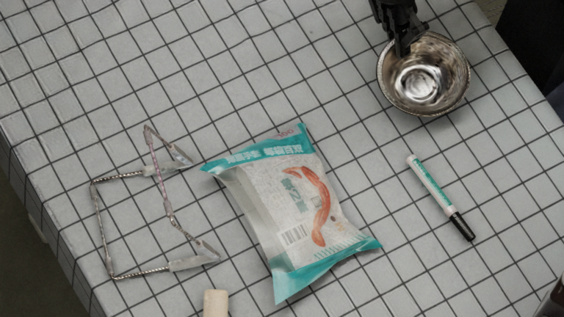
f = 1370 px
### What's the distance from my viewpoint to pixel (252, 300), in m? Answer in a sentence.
From where the picture was taken, pixel (252, 300) is about 1.85 metres away.

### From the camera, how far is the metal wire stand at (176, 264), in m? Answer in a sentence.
Measured from the camera, the metal wire stand at (176, 264) is 1.85 metres away.

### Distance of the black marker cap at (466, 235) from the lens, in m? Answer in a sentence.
From where the picture was taken, the black marker cap at (466, 235) is about 1.90 metres away.

